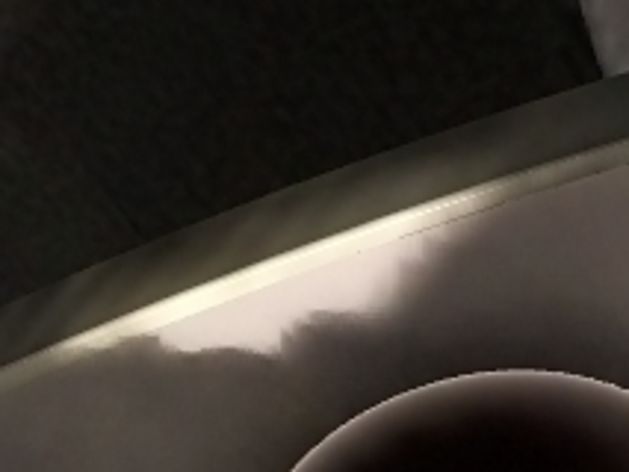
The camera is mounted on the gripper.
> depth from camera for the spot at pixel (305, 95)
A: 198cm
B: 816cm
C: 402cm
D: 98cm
D: 98cm
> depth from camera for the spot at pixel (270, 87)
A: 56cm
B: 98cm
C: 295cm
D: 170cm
B: 98cm
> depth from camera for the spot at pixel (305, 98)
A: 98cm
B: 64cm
A: 98cm
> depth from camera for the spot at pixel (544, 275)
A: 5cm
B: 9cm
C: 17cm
C: 17cm
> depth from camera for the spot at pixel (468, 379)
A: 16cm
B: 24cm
A: 16cm
